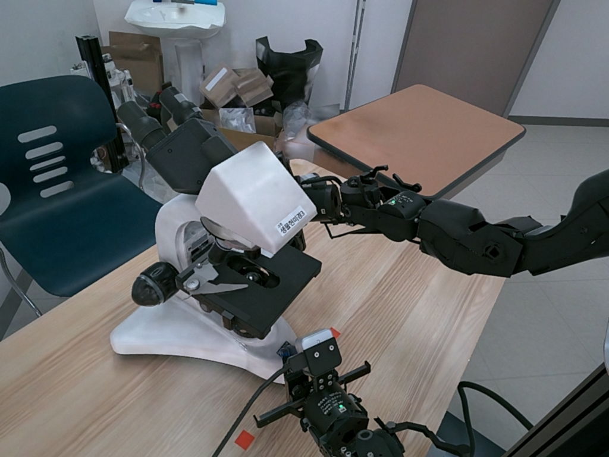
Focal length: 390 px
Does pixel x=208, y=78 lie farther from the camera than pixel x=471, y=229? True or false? True.
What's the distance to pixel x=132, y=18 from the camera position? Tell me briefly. Maybe 205 centimetres.
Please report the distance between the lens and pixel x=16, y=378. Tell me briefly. Roughly 57 centimetres.
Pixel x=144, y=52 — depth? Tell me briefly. About 216 centimetres.
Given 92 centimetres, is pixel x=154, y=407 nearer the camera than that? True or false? True.
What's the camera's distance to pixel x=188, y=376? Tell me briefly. About 60 centimetres from the camera.
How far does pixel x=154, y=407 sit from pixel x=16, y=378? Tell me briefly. Roughly 21 centimetres in a straight line.
